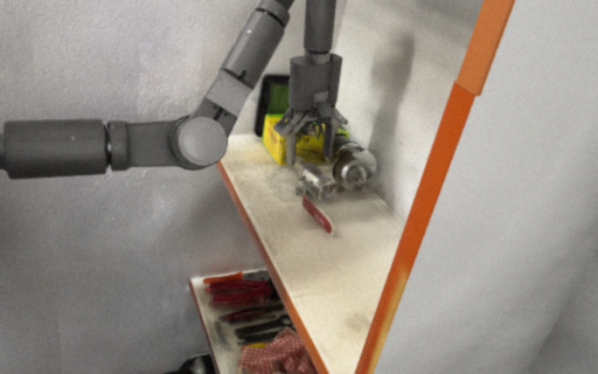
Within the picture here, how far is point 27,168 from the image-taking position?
673 mm

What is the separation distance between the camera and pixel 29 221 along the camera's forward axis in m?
1.040

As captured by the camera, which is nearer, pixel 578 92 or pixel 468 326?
pixel 578 92

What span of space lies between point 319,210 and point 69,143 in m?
0.398

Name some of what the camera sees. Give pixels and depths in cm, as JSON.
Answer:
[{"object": "black open end spanner", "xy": [262, 337], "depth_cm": 115.0}, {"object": "steel ball valve", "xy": [313, 181], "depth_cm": 92.4}, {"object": "grey starter motor", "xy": [347, 151], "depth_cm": 96.1}, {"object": "red handled pliers", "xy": [244, 296], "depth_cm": 120.0}, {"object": "dark red pliers", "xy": [268, 310], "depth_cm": 121.9}]

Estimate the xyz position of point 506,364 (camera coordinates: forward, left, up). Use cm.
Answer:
(61.5, -25.1, -21.4)

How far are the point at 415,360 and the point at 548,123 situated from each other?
272mm

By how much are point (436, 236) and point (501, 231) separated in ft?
0.252

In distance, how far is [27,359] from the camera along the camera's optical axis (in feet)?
4.016

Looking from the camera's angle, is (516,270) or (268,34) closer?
(516,270)

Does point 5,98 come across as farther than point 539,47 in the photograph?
Yes

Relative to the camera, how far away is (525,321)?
22.72 inches

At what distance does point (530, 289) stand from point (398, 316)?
16.9 cm

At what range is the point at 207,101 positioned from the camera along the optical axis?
728 millimetres

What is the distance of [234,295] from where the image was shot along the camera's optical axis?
1193 mm

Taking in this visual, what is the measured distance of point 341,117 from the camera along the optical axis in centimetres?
92.1

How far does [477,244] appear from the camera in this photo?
0.463 metres

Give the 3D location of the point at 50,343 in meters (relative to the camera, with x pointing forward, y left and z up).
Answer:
(1.225, 0.598, -0.375)
